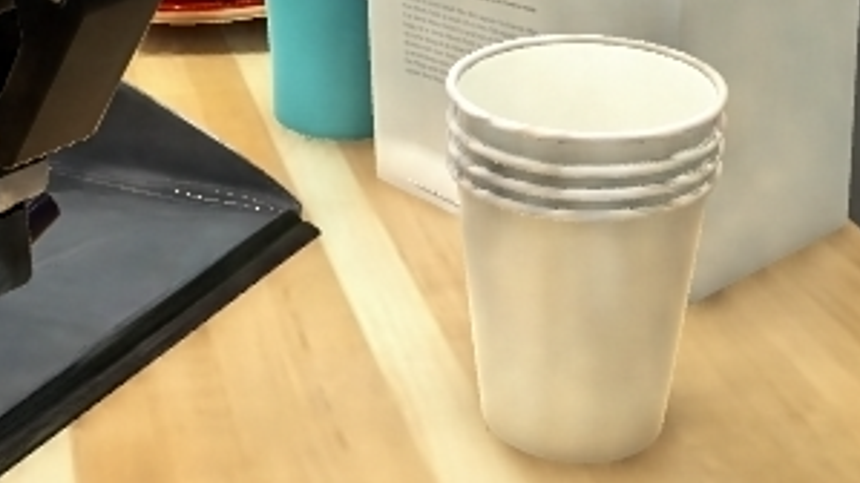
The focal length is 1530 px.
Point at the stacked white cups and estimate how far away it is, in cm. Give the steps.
Pixel: (611, 125)
Opposite edges: (586, 35), (586, 462)
Span in pixels = 462 - 35 = 427 px
Real span ≈ 12.9 cm
Distance from the camera = focal length * real span / span in pixels = 1530 * 12.9 / 427 = 46.2 cm
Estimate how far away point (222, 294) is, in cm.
56.0
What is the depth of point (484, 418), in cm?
48.2
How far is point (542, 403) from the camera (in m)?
0.452
